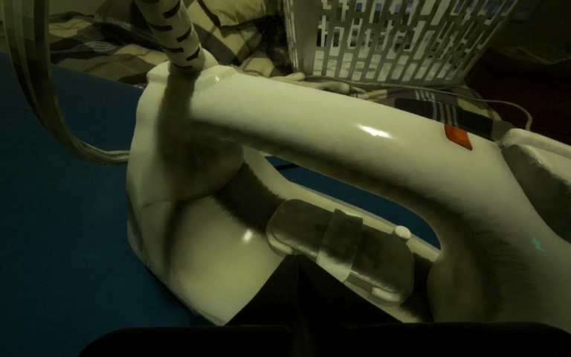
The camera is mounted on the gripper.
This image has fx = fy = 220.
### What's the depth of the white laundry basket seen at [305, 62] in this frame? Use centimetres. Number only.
52.1

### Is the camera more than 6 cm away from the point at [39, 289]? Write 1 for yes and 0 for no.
1

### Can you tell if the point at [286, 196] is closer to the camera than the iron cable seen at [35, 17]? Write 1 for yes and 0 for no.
0

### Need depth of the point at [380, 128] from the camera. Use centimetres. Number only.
6.2

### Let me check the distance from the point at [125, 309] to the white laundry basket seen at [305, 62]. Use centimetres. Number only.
54.7

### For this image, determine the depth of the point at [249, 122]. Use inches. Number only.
2.9

